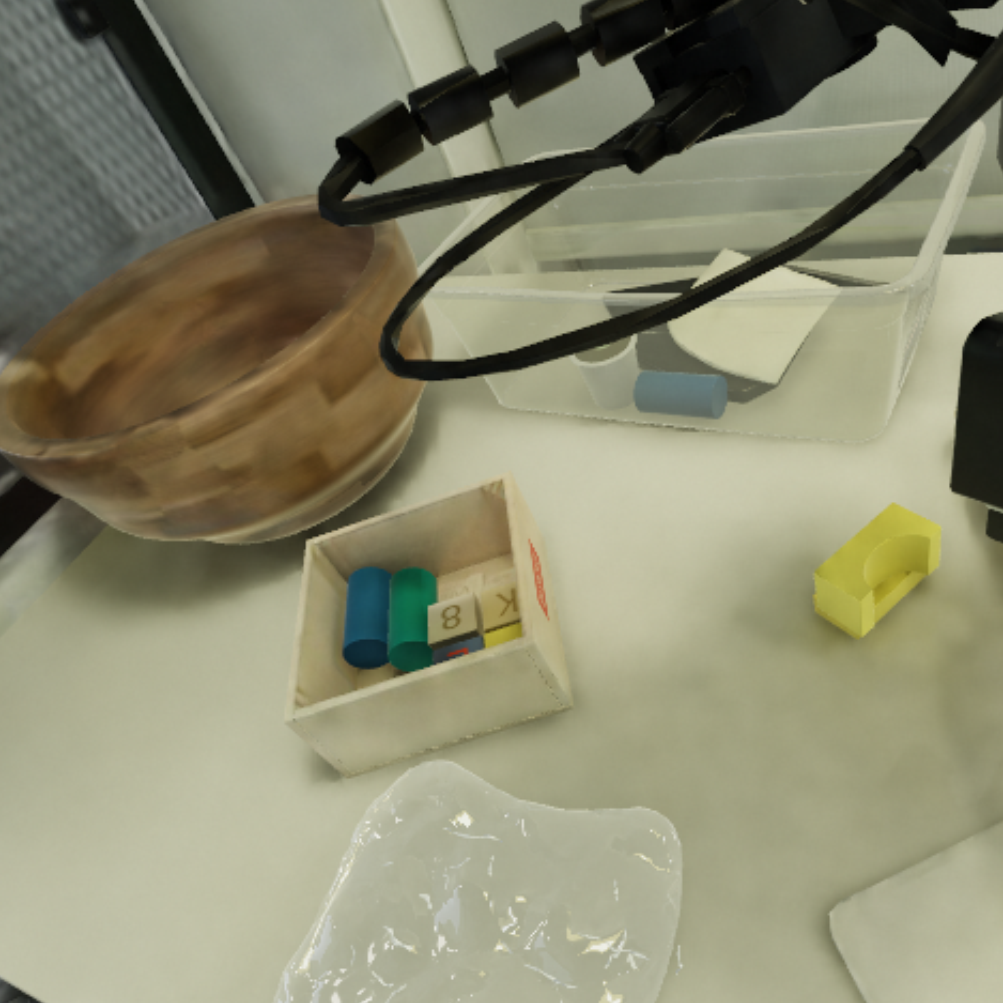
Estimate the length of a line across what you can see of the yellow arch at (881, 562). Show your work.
Real span: about 6.7 cm
Opposite edges: (827, 613), (928, 519)
Apparent span = sqrt((928 - 827)^2 + (613 - 519)^2) = 138 px
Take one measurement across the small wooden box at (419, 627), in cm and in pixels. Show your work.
Real span: about 14.8 cm
Opposite edges: (291, 668), (553, 586)
Apparent span = sqrt((553 - 291)^2 + (668 - 586)^2) = 275 px
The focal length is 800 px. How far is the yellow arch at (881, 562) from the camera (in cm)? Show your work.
Depth = focal length * real span / apparent span = 800 * 6.7 / 138 = 38.8 cm
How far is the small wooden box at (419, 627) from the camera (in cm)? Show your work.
Depth = focal length * real span / apparent span = 800 * 14.8 / 275 = 43.1 cm
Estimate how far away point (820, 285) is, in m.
0.563
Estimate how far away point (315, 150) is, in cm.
75.1
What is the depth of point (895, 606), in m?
0.421
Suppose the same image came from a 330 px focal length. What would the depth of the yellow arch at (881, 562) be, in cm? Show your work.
Depth = focal length * real span / apparent span = 330 * 6.7 / 138 = 16.0 cm
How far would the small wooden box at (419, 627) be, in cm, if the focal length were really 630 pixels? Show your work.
Depth = focal length * real span / apparent span = 630 * 14.8 / 275 = 33.9 cm
